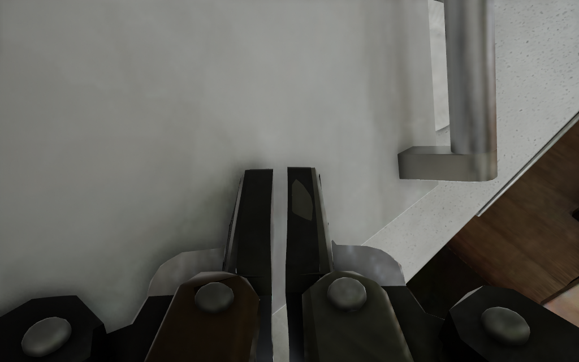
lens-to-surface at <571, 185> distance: 53 in.
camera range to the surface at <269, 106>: 4 in.
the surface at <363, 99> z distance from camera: 5 in.
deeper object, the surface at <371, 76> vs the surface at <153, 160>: The surface at <371, 76>.
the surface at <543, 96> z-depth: 23 in.
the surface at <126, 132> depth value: 3 in.
